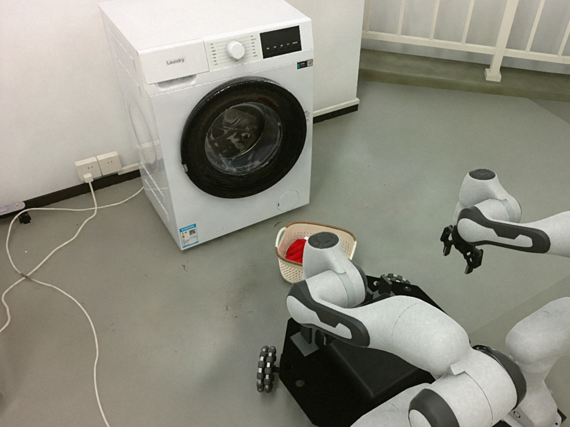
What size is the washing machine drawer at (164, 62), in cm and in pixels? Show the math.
Actual span ≈ 20.4 cm
Edges: (141, 67), (206, 54)
Apparent span = √((206 - 141)² + (67 - 54)²) = 66 px
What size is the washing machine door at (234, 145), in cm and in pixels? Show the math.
Actual span ≈ 47.8 cm
Edges: (195, 185), (289, 91)
Apparent span = √((289 - 195)² + (185 - 91)²) = 133 px
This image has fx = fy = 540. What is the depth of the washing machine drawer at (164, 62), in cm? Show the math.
Distance = focal length · actual span / apparent span = 540 · 20.4 / 66 = 166.9 cm
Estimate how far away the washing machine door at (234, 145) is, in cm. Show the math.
Distance = focal length · actual span / apparent span = 540 · 47.8 / 133 = 194.1 cm
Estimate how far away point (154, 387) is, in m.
1.750
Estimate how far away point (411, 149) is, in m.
2.839
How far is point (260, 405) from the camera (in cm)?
173.1
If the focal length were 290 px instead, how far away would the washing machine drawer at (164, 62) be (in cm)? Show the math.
Distance = focal length · actual span / apparent span = 290 · 20.4 / 66 = 89.6 cm
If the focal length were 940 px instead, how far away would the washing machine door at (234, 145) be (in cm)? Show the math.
Distance = focal length · actual span / apparent span = 940 · 47.8 / 133 = 337.8 cm
